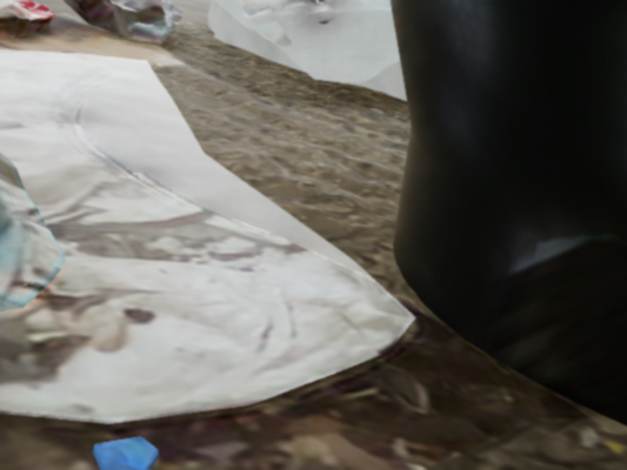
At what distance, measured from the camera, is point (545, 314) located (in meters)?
0.357

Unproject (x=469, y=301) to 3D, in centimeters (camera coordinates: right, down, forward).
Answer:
(6.8, 2.9, 39.1)

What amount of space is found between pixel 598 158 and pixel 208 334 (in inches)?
6.36

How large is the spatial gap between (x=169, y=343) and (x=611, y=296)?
16.7 centimetres

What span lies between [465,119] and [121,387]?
16.9 centimetres

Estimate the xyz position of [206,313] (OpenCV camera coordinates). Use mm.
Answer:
(-44, 32, 374)

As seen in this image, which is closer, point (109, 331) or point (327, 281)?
point (109, 331)

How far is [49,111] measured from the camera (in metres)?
0.631

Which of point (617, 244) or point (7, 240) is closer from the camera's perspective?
point (617, 244)

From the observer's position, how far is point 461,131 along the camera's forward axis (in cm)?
36.9

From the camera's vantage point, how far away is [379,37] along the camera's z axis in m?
0.828

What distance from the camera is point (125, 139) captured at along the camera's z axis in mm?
595

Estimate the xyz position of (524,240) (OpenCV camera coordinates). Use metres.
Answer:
(0.084, 0.002, 0.358)

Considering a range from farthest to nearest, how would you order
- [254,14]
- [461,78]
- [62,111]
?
[254,14] > [62,111] > [461,78]

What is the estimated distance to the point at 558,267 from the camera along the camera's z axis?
34.8 centimetres

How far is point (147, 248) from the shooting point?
42.6 cm

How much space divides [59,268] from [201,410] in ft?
0.337

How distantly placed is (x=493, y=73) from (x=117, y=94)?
1.450ft

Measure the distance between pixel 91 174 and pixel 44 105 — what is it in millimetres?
156

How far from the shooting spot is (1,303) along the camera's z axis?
1.142 ft

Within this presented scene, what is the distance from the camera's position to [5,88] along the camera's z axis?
0.673 m

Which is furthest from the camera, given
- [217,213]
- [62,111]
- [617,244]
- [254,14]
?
[254,14]

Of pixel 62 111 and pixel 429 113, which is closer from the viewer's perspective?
pixel 429 113
